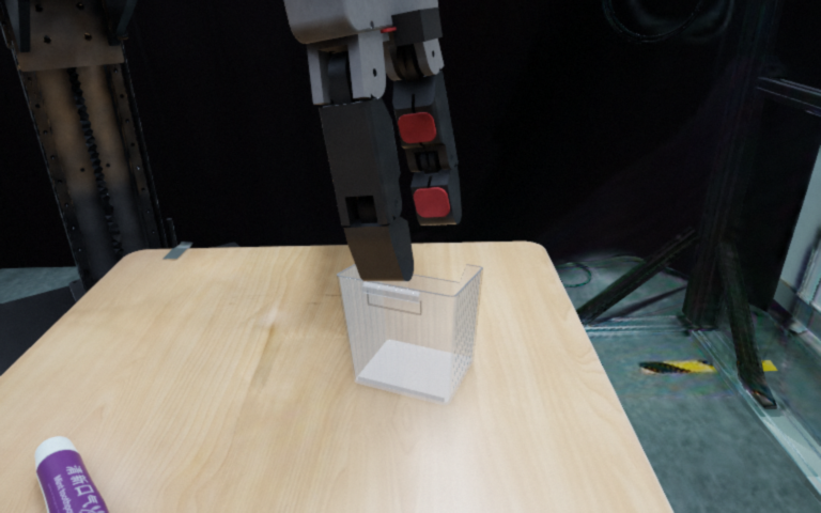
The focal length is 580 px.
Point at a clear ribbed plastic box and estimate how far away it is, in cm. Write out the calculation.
Pixel: (390, 352)
Edge pixels: (346, 334), (476, 334)
Apparent span = 476 − 346 = 130 px
Real span ≈ 12.3 cm
Distance from the camera = focal length × real span ÷ apparent span = 580 × 12.3 ÷ 130 = 54.9 cm
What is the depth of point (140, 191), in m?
1.02
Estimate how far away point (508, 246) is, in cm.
82.3
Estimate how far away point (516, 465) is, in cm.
45.5
